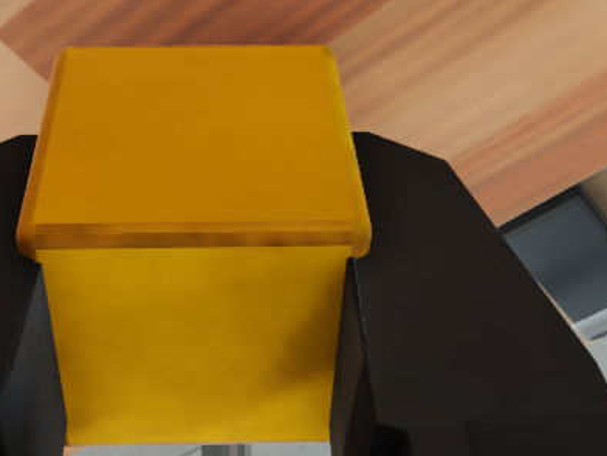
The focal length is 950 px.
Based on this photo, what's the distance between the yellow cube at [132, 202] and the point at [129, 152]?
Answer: 0.7 cm
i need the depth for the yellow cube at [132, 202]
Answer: 7.9 cm
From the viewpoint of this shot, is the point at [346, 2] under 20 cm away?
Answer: Yes
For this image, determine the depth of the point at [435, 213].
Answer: 8.6 cm
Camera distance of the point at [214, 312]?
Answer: 8.3 cm
